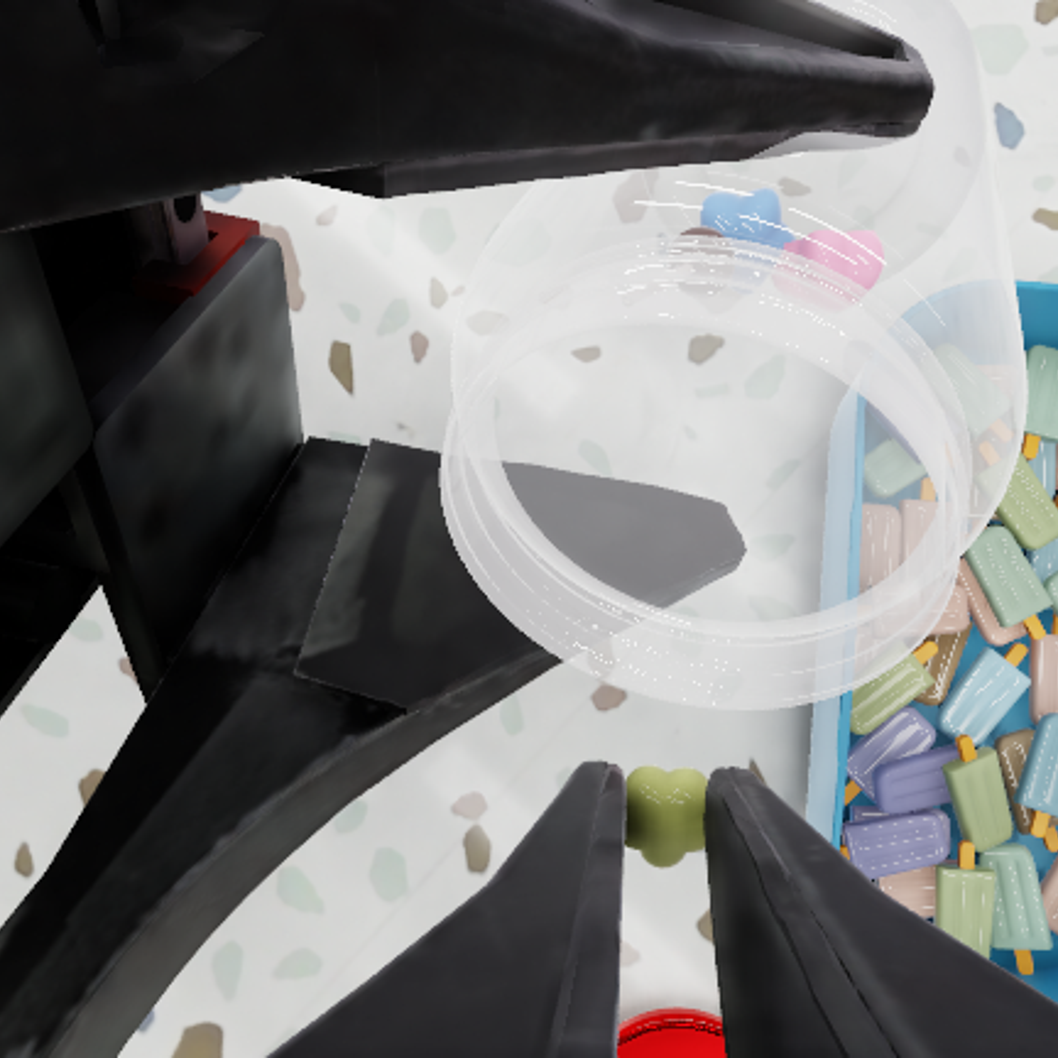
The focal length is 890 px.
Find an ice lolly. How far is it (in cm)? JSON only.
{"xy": [1054, 777], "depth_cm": 24.7}
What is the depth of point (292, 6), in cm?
5.4
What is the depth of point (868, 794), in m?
0.25
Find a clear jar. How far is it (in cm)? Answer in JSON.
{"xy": [819, 302], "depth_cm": 8.2}
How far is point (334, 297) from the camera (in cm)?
28.1
